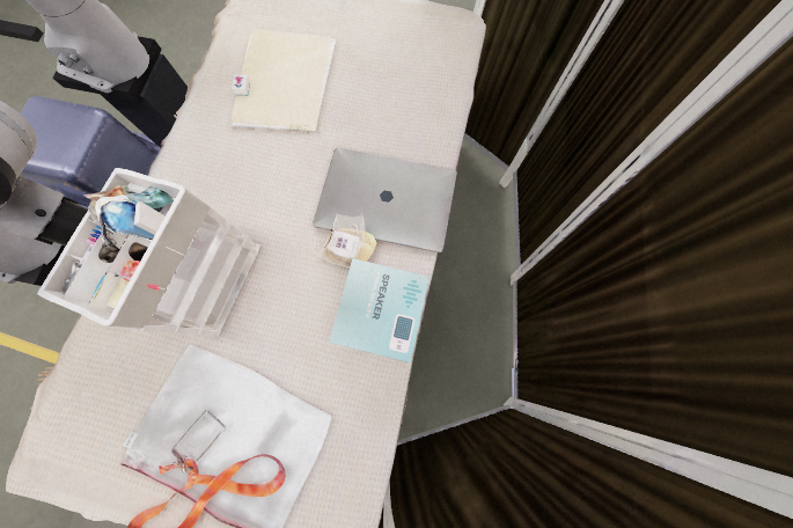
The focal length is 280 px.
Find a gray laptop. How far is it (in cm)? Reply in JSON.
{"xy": [399, 213], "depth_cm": 64.2}
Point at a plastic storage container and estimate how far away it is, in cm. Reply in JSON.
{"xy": [199, 301], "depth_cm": 52.2}
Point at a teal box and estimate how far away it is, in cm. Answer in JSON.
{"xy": [380, 309], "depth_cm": 51.5}
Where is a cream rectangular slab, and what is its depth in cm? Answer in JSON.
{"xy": [271, 58], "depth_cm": 74.1}
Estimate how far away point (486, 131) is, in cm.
134.3
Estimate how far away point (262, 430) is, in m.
0.554
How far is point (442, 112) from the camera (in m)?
0.724
